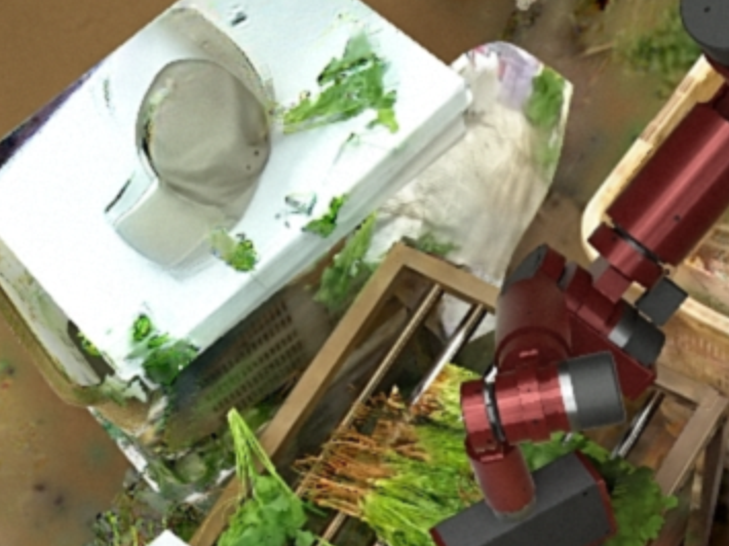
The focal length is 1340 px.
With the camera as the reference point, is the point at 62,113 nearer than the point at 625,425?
Yes

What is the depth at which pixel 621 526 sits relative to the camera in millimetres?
1431

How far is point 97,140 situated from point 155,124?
153 mm

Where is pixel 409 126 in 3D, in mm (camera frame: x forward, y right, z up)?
(1734, 56, 185)

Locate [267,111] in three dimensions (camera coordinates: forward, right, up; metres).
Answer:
(1.795, -0.129, 0.213)

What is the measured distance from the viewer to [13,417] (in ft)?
8.54

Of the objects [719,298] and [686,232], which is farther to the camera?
[719,298]

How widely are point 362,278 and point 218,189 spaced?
39.9 centimetres

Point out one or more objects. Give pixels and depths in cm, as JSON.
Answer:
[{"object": "beige cap", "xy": [194, 138], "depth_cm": 168.7}, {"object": "white foam lid", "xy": [313, 249], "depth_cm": 173.9}]

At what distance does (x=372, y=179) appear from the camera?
5.706 ft

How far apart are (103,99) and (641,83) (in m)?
1.25

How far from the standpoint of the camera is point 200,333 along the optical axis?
1687mm

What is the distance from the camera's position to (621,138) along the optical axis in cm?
267.1

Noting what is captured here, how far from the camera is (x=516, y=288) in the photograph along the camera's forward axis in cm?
121.4

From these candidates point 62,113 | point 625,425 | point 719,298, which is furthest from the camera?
point 625,425

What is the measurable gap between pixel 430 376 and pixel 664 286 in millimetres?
400

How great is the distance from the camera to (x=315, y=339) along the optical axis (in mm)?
2094

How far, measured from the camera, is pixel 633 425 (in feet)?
5.11
